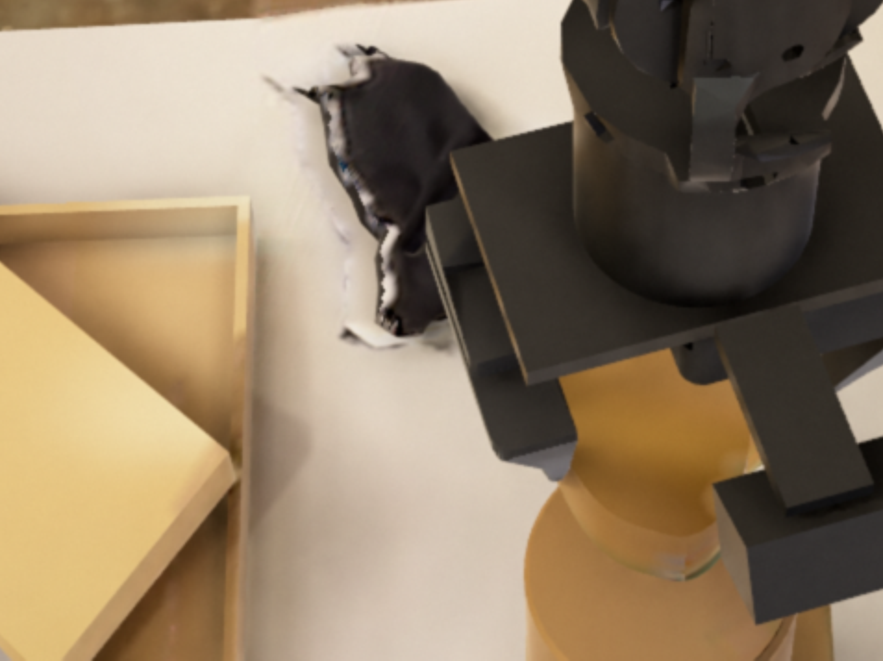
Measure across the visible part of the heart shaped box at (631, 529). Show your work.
Real size ≈ 4.2 cm
Edge pixels: (568, 506), (716, 560)
Size in the image = √((716 − 568)² + (560 − 506)²) = 158 px
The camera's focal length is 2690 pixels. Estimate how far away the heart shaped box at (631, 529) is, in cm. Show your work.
Distance = focal length × real size / size in the image = 2690 × 4.2 / 158 = 71.5 cm
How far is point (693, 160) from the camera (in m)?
0.546
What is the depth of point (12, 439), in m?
0.851
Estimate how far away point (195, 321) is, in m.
0.918
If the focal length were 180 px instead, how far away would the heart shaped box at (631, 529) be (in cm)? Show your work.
Distance = focal length × real size / size in the image = 180 × 4.2 / 158 = 4.8 cm
